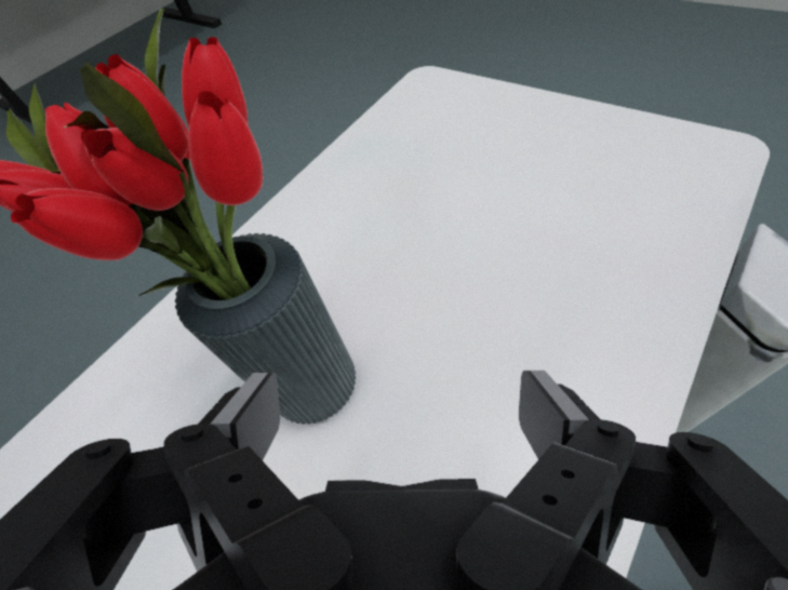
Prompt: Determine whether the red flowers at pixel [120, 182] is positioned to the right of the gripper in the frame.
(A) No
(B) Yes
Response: (A)

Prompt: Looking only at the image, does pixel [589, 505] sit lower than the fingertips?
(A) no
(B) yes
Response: (B)

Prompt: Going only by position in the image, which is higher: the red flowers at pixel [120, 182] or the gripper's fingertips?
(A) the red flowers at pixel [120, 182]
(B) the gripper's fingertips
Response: (A)

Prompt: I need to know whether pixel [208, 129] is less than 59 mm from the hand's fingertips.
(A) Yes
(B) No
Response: (B)

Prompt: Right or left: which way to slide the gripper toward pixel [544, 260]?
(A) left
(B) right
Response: (B)

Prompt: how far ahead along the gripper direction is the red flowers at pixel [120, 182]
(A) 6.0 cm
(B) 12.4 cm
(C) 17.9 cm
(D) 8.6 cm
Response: (A)

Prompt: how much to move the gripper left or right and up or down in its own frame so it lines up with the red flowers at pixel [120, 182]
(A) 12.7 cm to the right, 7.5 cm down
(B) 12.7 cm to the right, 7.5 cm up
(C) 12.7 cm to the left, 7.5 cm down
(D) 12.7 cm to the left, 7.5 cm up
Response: (D)

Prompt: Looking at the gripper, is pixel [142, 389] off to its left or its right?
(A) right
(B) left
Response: (B)

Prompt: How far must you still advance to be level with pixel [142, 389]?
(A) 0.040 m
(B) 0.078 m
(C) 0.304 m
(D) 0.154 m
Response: (C)

